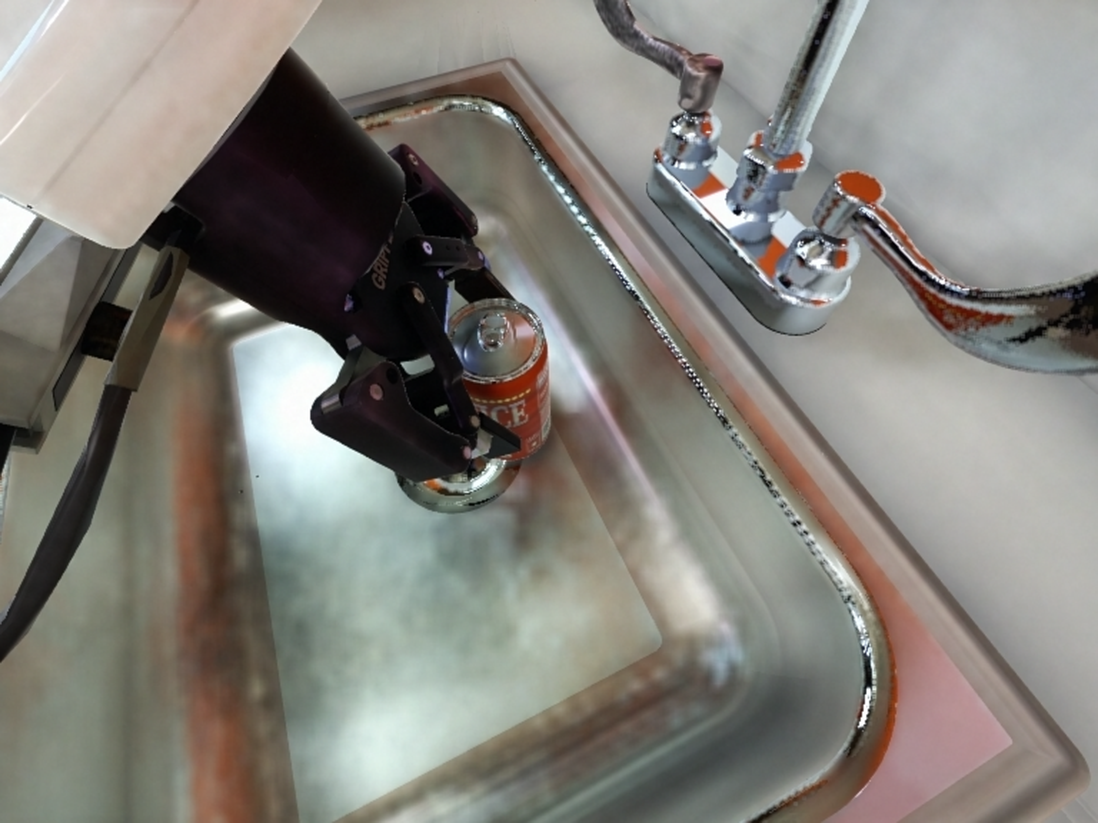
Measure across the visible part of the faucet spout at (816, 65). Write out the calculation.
Real span ≈ 1.6 cm
Edge pixels: (796, 56), (834, 74)
Span in the image = √((834 − 796)² + (74 − 56)²) = 42 px
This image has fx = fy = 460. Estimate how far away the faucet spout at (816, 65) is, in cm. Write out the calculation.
Distance from the camera = focal length × real span ÷ span in the image = 460 × 1.6 ÷ 42 = 17.5 cm
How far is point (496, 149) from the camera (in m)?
0.34
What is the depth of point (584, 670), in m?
0.25
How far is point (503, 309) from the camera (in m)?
0.25
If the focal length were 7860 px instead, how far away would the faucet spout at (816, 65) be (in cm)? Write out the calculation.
Distance from the camera = focal length × real span ÷ span in the image = 7860 × 1.6 ÷ 42 = 299.4 cm
